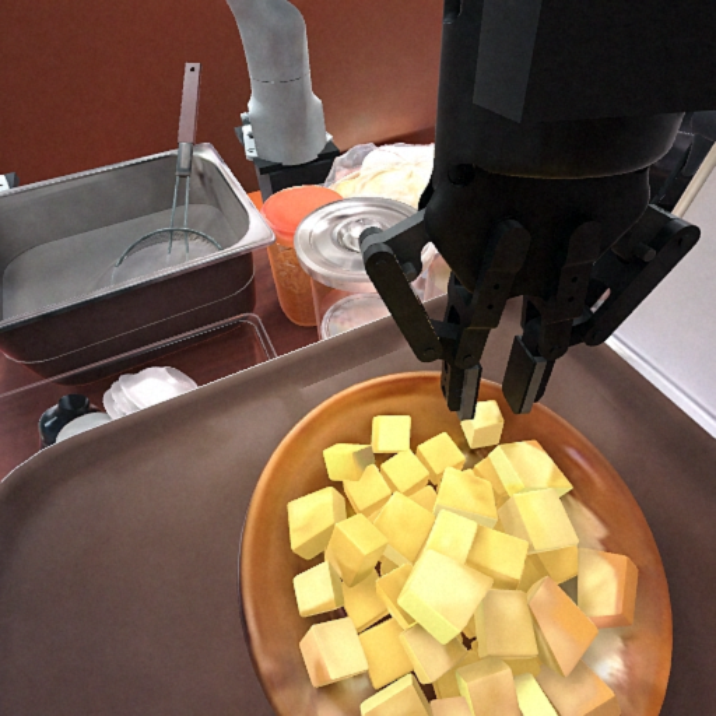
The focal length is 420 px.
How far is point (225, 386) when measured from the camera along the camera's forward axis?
279 mm

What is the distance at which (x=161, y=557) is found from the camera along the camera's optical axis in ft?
0.74

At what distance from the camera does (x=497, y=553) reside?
176 mm

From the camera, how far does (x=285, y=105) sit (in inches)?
29.91

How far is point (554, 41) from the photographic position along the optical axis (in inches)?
2.48

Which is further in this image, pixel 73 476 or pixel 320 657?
pixel 73 476

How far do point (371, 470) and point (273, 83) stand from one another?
0.76 meters

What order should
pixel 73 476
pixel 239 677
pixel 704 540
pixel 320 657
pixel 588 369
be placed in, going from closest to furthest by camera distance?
1. pixel 320 657
2. pixel 239 677
3. pixel 704 540
4. pixel 73 476
5. pixel 588 369

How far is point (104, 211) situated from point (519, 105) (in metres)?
0.64

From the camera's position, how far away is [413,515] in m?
0.20

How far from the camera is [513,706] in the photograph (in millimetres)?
155

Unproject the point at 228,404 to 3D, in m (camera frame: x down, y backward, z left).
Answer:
(0.031, -0.279, 0.087)

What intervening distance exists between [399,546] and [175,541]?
126 millimetres

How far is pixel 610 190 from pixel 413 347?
0.09 meters

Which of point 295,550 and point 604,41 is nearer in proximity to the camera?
point 604,41

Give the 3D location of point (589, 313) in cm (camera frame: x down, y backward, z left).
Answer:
(-2.0, -19.0, -10.5)

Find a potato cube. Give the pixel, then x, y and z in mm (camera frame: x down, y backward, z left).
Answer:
[485, 416], at (32, -229, -70)

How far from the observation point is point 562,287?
16.3cm
